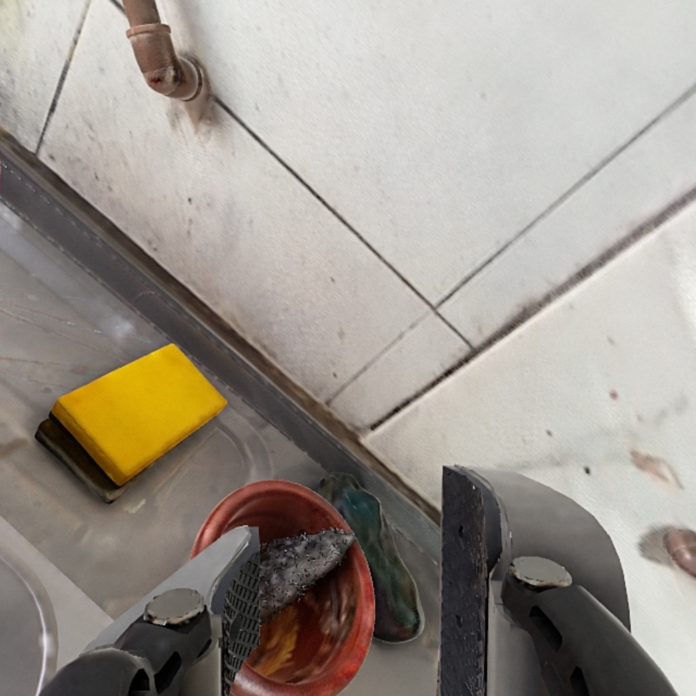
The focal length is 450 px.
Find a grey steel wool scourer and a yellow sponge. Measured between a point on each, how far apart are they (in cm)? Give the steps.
Grey steel wool scourer: pixel (284, 557), depth ≈ 30.2 cm
Yellow sponge: pixel (147, 396), depth ≈ 35.8 cm
Difference in the image plane ≈ 15.3 cm
Depth difference = 35.8 - 30.2 = 5.6 cm
Distance = sqrt(difference in the image plane^2 + depth difference^2) = sqrt(15.3^2 + 5.6^2) = 16.3 cm
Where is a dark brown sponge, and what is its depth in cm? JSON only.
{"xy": [71, 457], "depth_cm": 32.1}
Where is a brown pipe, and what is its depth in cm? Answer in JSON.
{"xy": [174, 76], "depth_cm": 32.5}
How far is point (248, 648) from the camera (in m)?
0.093
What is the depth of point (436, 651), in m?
0.429
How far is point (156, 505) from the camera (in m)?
0.354
